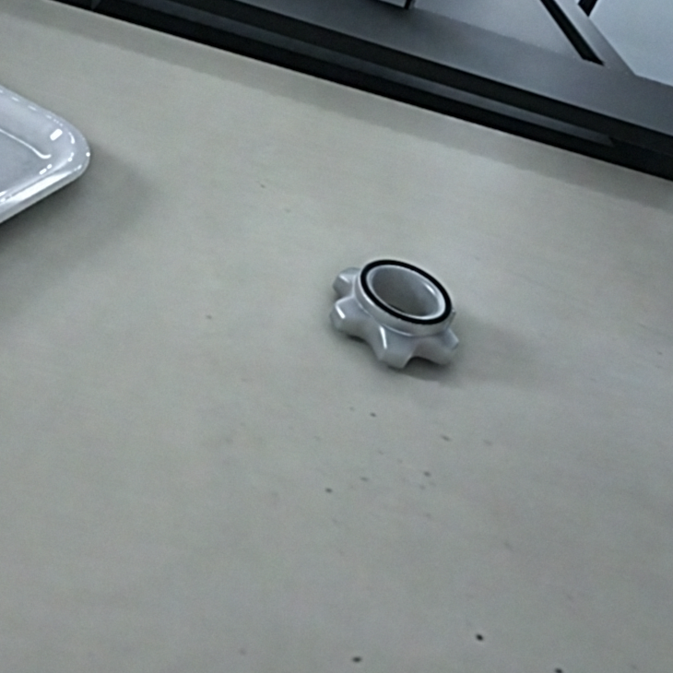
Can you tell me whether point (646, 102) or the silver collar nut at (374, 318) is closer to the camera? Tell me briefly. Should be the silver collar nut at (374, 318).
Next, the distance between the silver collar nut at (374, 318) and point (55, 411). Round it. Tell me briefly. Close to 5 inches.
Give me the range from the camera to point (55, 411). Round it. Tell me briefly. Around 9 inches.
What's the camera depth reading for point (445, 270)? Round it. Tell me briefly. Roughly 14 inches from the viewpoint.
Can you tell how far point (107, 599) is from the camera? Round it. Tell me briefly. Somewhere near 7 inches.
